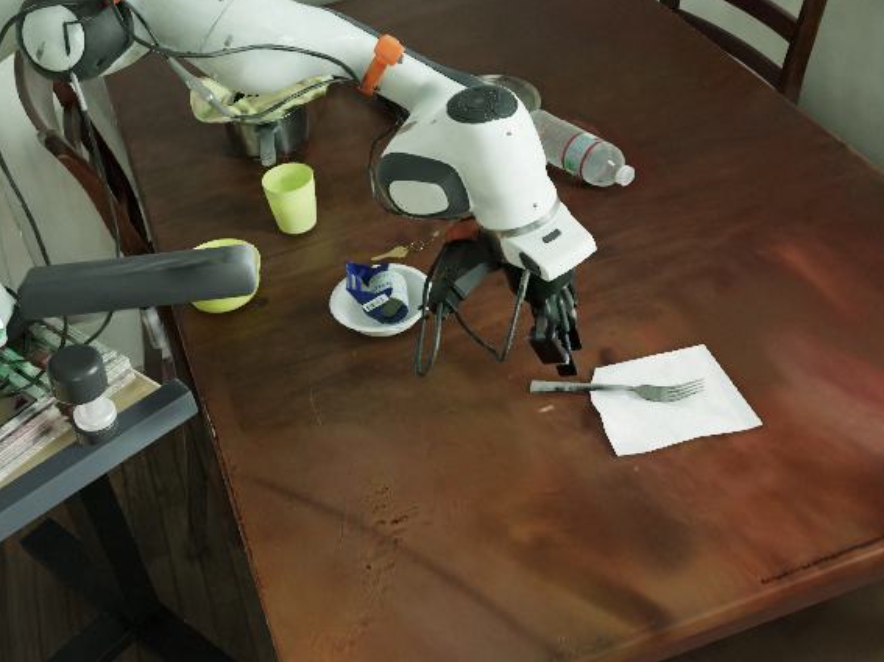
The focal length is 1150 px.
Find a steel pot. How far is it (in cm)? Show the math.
Position in the image: (273, 136)
Edge pixels: (230, 147), (309, 128)
Apparent size = sqrt((309 - 230)^2 + (147 - 128)^2) = 81 px
True size: about 13.3 cm
Depth = focal length * true size / apparent size = 1150 * 13.3 / 81 = 188.8 cm
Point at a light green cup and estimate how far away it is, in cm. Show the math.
Position in the image: (297, 193)
Edge pixels: (286, 163), (291, 233)
Apparent size = sqrt((291 - 286)^2 + (233 - 163)^2) = 70 px
True size: about 10.4 cm
Depth = focal length * true size / apparent size = 1150 * 10.4 / 70 = 170.9 cm
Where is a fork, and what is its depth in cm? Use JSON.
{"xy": [663, 391], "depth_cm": 134.4}
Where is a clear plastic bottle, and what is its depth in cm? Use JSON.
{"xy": [572, 140], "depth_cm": 166.9}
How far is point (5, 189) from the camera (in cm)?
232.2
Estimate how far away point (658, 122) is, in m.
1.783
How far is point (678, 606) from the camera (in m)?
1.128
